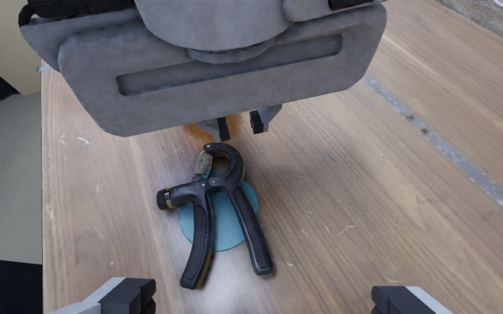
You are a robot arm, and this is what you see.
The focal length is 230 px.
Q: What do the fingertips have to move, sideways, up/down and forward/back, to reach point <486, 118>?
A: Move the gripper 307 millimeters to the right, 107 millimeters up and 231 millimeters forward.
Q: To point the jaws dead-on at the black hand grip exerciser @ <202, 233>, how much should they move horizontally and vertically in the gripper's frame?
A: The alignment correction needed for the black hand grip exerciser @ <202, 233> in gripper coordinates is 56 millimeters to the left and 20 millimeters down.
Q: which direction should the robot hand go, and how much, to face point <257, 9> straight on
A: Just 2 millimeters to the left and 111 millimeters up.
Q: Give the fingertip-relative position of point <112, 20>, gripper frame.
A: Move 76 millimeters to the left, 123 millimeters up and 28 millimeters forward.
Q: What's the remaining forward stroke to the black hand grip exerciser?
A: The black hand grip exerciser: 132 millimeters.
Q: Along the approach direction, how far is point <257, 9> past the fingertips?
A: 5 millimeters or so.
